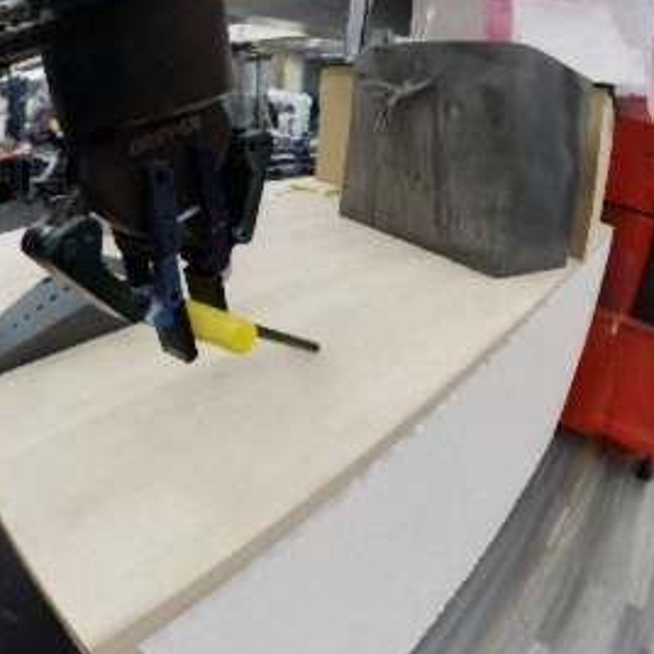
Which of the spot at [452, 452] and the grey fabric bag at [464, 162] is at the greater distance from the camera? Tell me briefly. The grey fabric bag at [464, 162] sits farther back.
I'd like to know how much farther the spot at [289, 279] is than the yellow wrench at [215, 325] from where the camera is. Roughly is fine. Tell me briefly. 0.34 metres more distance.
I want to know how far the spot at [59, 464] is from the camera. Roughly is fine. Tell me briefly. About 0.26 metres from the camera.
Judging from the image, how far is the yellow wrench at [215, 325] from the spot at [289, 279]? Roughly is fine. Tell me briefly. The distance is about 0.35 metres.
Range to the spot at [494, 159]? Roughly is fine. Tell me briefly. Around 0.59 metres.
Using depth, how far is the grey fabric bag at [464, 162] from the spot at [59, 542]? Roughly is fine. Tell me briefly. roughly 0.62 metres
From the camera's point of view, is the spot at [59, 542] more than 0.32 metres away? no
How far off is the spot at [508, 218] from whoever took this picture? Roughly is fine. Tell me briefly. About 0.61 metres.
